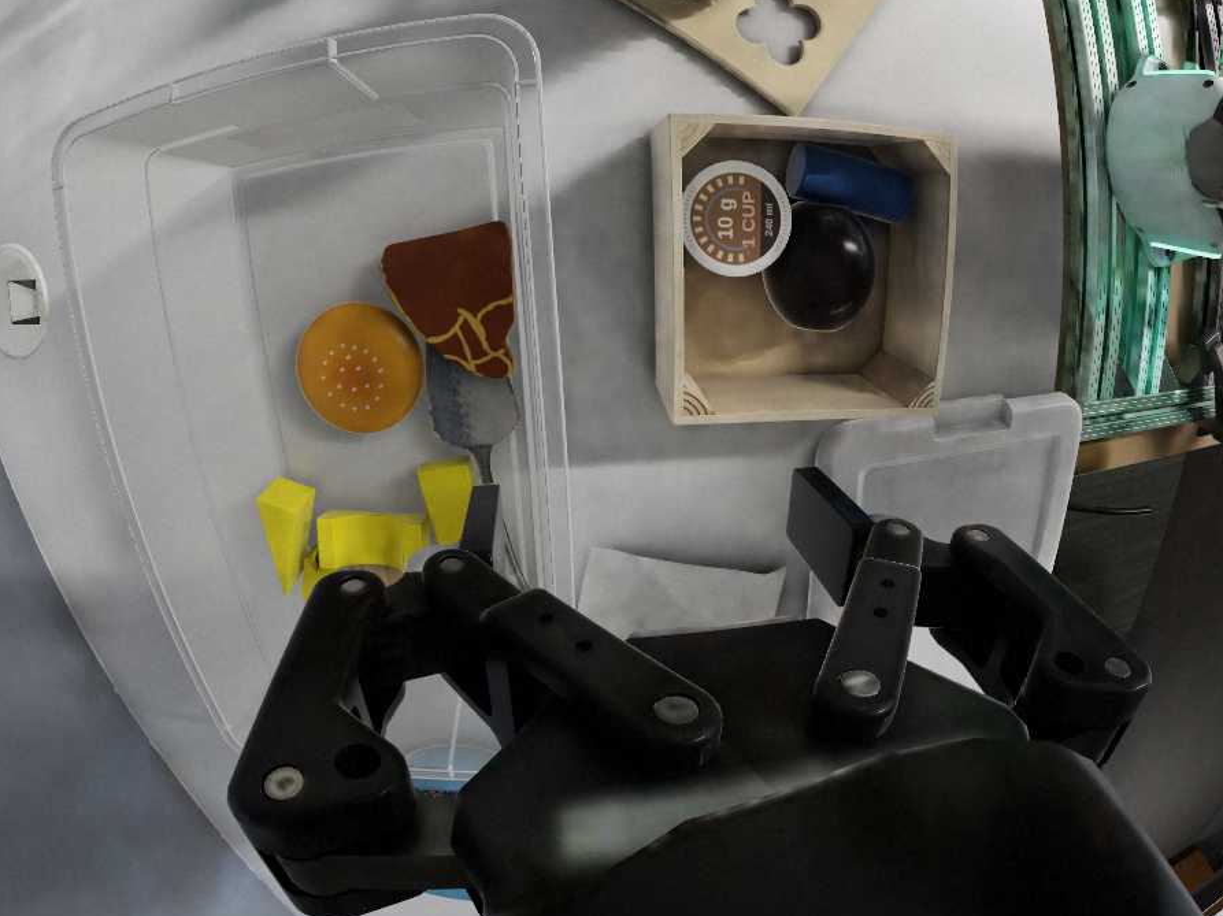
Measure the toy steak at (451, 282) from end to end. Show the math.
Physical size ≈ 7.0 cm
Edge pixels: (441, 234), (472, 373)
Size in the image = √((472 - 441)² + (373 - 234)²) = 142 px
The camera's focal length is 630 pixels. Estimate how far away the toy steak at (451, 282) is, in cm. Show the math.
Distance = focal length · physical size / size in the image = 630 · 7.0 / 142 = 31.1 cm
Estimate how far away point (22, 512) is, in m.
0.37
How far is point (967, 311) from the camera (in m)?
0.30
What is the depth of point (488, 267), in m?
0.29
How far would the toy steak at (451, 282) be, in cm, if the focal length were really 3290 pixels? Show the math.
Distance = focal length · physical size / size in the image = 3290 · 7.0 / 142 = 162.2 cm
